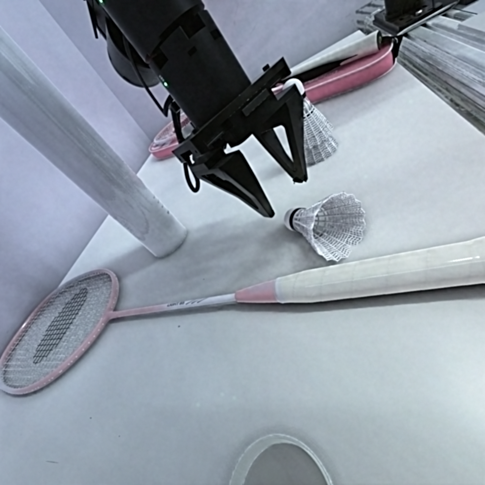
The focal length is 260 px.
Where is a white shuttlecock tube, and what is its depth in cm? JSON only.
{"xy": [42, 118], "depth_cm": 26.6}
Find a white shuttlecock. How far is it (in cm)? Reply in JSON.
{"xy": [305, 216], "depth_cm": 23.7}
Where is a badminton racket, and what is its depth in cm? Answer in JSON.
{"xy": [385, 273], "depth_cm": 18.4}
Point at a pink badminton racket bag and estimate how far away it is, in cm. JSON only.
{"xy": [352, 72], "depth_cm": 43.4}
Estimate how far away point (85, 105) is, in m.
0.761
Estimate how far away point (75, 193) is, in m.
0.649
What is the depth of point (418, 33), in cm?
45.3
